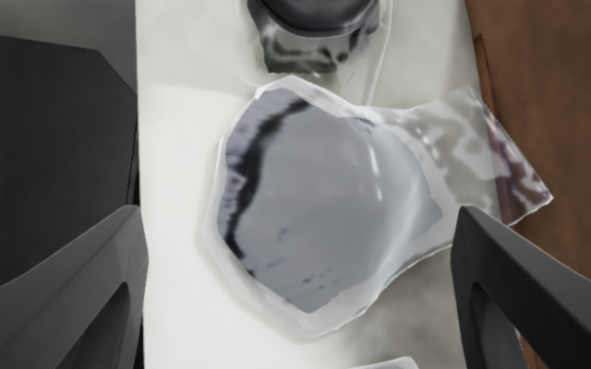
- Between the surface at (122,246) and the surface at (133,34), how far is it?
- 1.068 m.
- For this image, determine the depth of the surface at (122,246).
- 0.105 m.
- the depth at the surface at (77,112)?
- 0.786 m.
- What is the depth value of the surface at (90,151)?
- 0.776 m.
